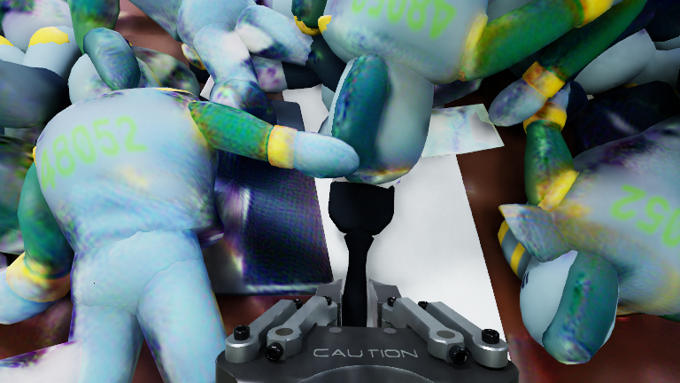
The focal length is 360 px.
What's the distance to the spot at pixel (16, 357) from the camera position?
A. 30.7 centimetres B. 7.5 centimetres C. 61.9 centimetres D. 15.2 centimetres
D

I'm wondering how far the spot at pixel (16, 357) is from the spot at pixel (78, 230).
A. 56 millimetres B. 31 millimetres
A

